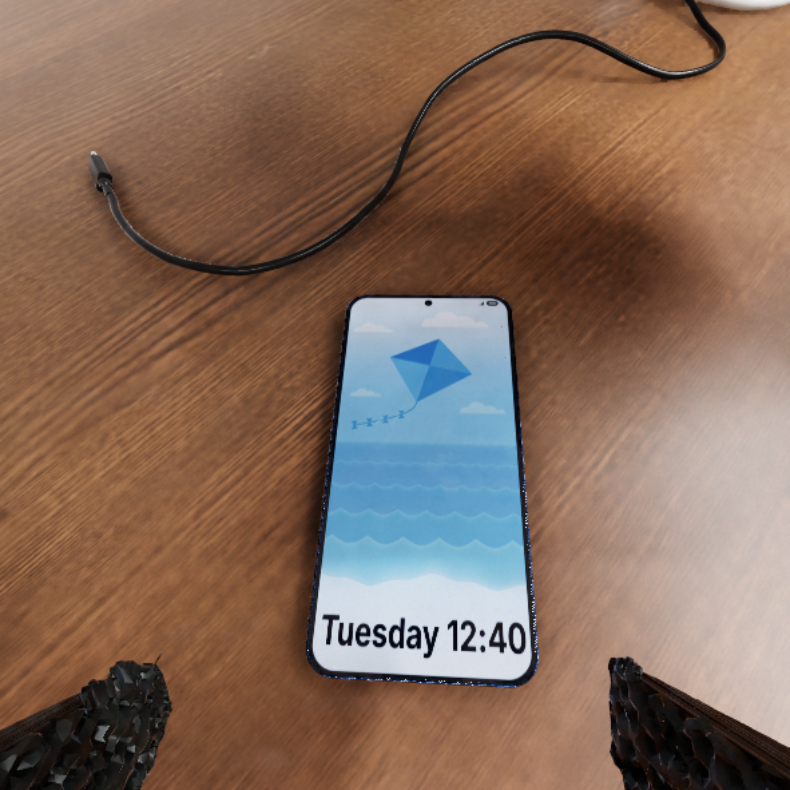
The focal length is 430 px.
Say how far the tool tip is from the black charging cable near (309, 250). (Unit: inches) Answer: 7.4in.
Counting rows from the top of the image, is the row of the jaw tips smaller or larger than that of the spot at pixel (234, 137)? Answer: Larger.
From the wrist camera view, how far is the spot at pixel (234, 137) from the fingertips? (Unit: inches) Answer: 12.1in.
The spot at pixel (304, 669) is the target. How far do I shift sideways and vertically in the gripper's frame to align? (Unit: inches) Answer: 1.2in left, 1.4in down.
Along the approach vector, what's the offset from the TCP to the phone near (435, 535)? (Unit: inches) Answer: 2.6in.
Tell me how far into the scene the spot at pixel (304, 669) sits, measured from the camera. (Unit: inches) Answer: 5.7in.
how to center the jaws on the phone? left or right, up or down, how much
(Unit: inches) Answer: 0.6in right, 0.1in up.
